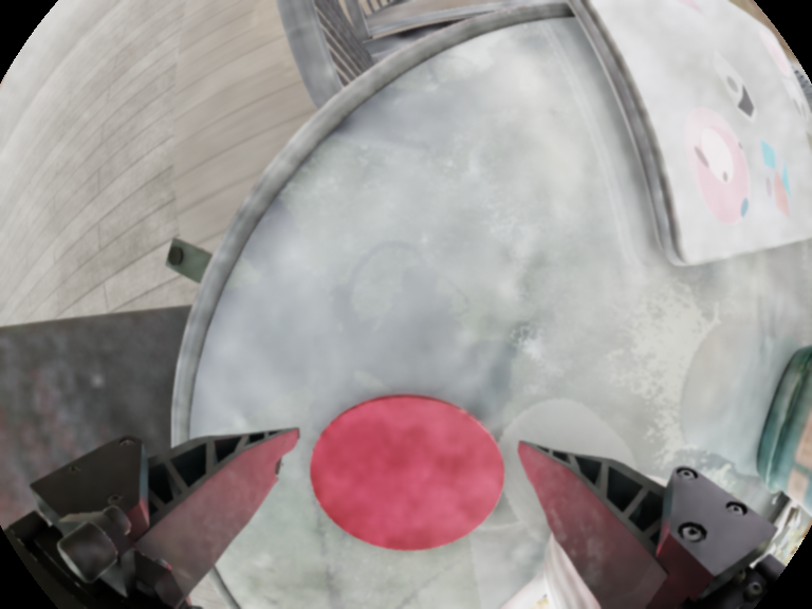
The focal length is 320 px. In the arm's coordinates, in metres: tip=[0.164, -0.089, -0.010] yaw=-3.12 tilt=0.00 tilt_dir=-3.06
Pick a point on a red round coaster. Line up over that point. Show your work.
Red round coaster: pixel (410, 501)
Where the gripper would land: (410, 426)
Error right in the picture ≈ 0.003 m
Error up in the picture ≈ -0.040 m
Picture right, in the arm's axes = (cos(yaw), sin(yaw)) = (cos(-3.12), sin(-3.12)) = (-1.000, -0.022)
Picture up, in the arm's axes = (-sin(yaw), cos(yaw)) = (0.022, -1.000)
Move = error right × picture right + error up × picture up = 0.003 × (-1.000, -0.022) + (-0.040) × (0.022, -1.000) = (-0.004, 0.040) m
New position = tip + move = (0.164, -0.089) + (-0.004, 0.040) = (0.160, -0.049) m
Distance to move = √((-0.004)² + 0.040²) = 0.040 m
Lined up to begin with (within 0.02 m)? 0.040 ≥ 0.02, so no
